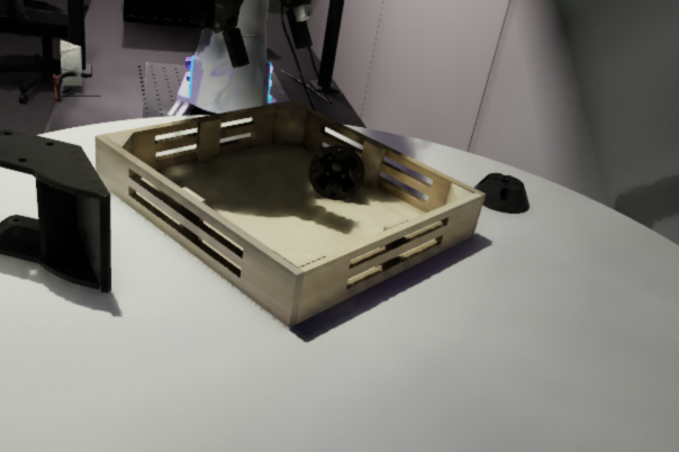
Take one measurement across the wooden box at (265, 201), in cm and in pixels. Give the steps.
Real size ≈ 32.8 cm
Edges: (120, 131), (406, 269)
Size in pixels = √((406 - 120)² + (269 - 131)²) = 318 px
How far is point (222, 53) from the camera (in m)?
1.159
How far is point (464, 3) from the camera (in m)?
2.382
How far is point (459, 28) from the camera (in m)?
2.421
